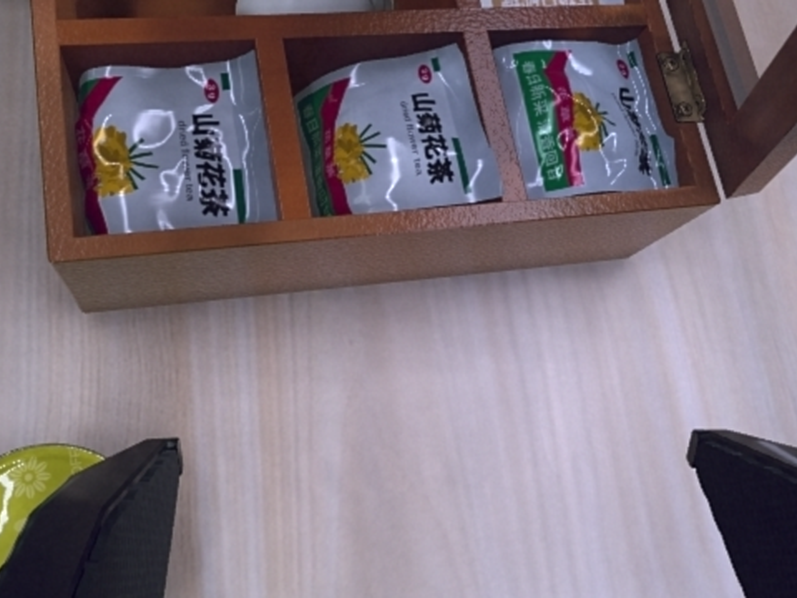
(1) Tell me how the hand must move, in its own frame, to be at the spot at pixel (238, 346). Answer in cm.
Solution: left by 4.5, down by 4.9, forward by 12.2
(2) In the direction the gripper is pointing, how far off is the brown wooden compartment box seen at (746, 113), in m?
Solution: 0.112
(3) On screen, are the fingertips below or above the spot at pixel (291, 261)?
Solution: Below.
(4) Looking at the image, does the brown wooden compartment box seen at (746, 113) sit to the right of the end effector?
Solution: Yes.
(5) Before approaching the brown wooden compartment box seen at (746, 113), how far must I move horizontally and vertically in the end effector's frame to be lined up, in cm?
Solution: right by 9.5, up by 2.7
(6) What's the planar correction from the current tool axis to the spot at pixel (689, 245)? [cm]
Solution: right by 11.9, down by 3.3
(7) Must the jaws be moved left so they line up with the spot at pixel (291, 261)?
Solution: Yes.
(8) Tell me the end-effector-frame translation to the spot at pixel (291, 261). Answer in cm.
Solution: left by 2.7, down by 1.5, forward by 10.9
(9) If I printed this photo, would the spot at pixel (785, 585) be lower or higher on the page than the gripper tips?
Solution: Lower.
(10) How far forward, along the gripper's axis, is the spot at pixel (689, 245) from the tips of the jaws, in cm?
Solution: 17.2
